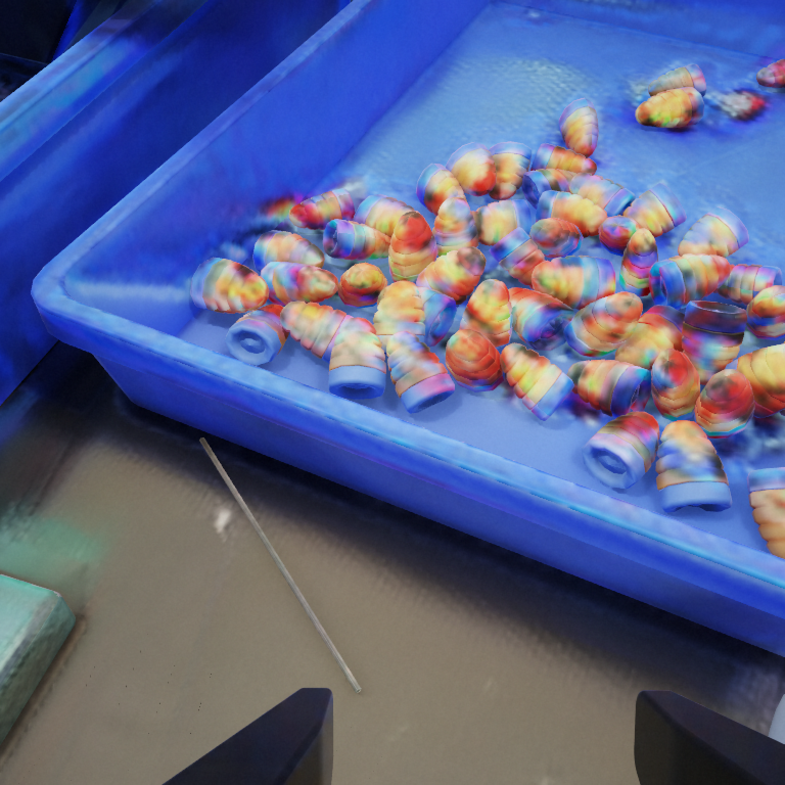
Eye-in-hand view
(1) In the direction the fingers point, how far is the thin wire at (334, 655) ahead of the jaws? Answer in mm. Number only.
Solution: 172
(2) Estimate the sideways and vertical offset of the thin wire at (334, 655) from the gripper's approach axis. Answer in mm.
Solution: left: 34, down: 68
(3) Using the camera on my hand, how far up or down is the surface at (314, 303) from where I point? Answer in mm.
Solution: up: 56
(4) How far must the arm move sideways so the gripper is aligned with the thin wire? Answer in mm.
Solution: left: 34
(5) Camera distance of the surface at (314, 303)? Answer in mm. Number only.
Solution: 373
